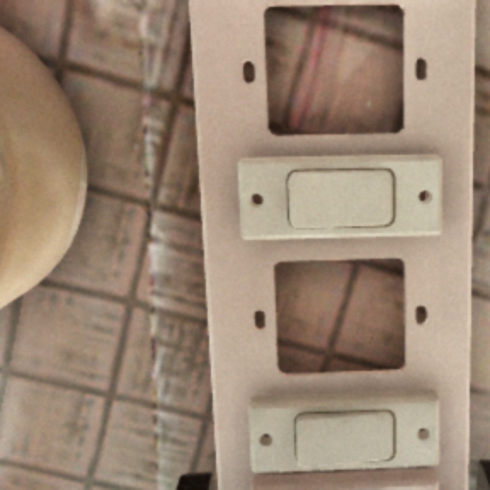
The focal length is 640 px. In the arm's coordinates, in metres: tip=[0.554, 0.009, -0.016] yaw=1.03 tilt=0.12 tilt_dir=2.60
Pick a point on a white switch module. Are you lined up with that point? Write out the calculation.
White switch module: pixel (354, 439)
Going straight down, the gripper lands at: (344, 453)
Gap right in the image ≈ 0.003 m
Gap up in the image ≈ 0.004 m
Image right, in the arm's axes = (cos(yaw), sin(yaw)) = (cos(1.03), sin(1.03)) = (0.515, 0.857)
Image up, in the arm's axes = (-sin(yaw), cos(yaw)) = (-0.857, 0.515)
Move = gap right × image right + gap up × image up = 0.003 × (0.515, 0.857) + 0.004 × (-0.857, 0.515) = (-0.002, 0.005) m
Target = tip + move = (0.554, 0.009) + (-0.002, 0.005) = (0.552, 0.014) m
Distance to move = √((-0.002)² + 0.005²) = 0.005 m
Lined up (within 0.02 m)? 0.005 < 0.02, so yes
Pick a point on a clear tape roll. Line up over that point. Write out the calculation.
Clear tape roll: pixel (22, 245)
Going straight down, the gripper lands at: (344, 453)
Gap right in the image ≈ -0.080 m
Gap up in the image ≈ 0.069 m
Image right, in the arm's axes = (cos(yaw), sin(yaw)) = (cos(1.03), sin(1.03)) = (0.515, 0.857)
Image up, in the arm's axes = (-sin(yaw), cos(yaw)) = (-0.857, 0.515)
Move = gap right × image right + gap up × image up = -0.080 × (0.515, 0.857) + 0.069 × (-0.857, 0.515) = (-0.100, -0.033) m
Target = tip + move = (0.554, 0.009) + (-0.100, -0.033) = (0.454, -0.024) m
Distance to move = √((-0.100)² + (-0.033)²) = 0.105 m
Lined up before moving (within 0.02 m)? 0.105 ≥ 0.02, so no
